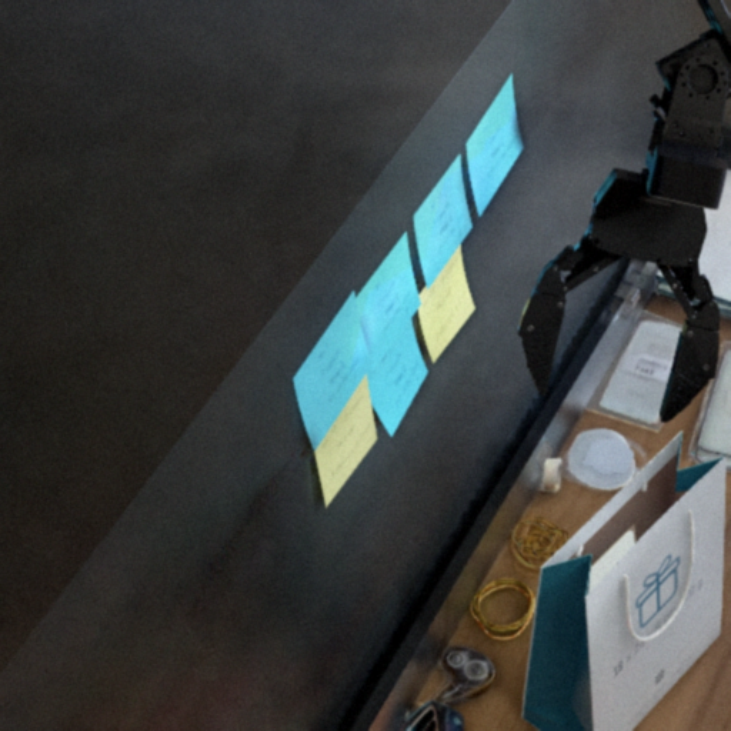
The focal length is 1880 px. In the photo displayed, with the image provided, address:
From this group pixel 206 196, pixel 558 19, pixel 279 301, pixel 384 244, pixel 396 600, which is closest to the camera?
pixel 206 196

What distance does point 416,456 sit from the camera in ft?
5.169

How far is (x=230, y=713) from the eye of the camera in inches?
54.76

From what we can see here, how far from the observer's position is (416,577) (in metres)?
1.681

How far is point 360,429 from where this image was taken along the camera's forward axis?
1.420 metres

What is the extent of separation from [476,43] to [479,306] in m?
0.274

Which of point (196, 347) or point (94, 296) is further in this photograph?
point (196, 347)

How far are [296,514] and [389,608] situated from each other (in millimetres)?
289

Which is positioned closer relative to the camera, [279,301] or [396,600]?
[279,301]

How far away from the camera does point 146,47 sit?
3.232ft

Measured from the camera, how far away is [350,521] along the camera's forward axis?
1486 mm

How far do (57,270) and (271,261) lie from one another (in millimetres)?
248

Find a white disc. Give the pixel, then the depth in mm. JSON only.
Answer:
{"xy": [604, 461], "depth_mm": 1838}

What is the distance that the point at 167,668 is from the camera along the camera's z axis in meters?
1.266

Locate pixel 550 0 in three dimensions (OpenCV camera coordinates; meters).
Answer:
(0.148, -0.292, 1.509)

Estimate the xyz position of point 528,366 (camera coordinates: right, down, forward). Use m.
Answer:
(0.120, 0.001, 1.387)

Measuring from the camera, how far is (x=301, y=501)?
54.43 inches

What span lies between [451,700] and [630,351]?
1.479 feet
